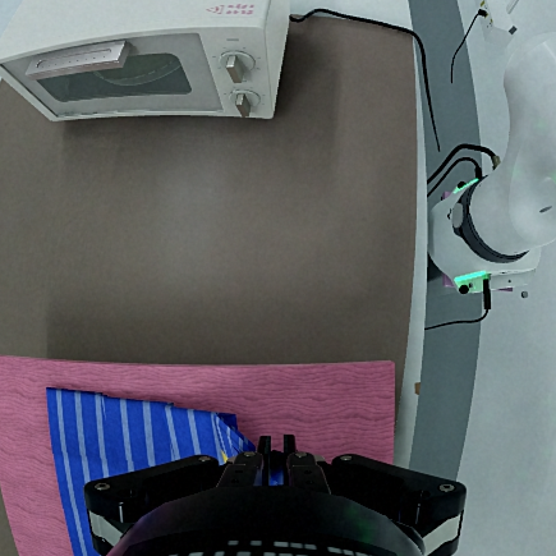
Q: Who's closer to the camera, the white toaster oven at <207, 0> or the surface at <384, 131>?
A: The white toaster oven at <207, 0>.
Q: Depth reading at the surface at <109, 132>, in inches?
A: 19.6 in.
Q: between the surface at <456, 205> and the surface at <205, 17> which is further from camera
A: The surface at <456, 205>.
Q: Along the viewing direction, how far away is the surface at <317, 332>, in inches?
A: 17.7 in.
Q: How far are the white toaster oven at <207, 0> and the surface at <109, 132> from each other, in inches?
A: 11.1 in.
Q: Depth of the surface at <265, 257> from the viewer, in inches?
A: 18.2 in.
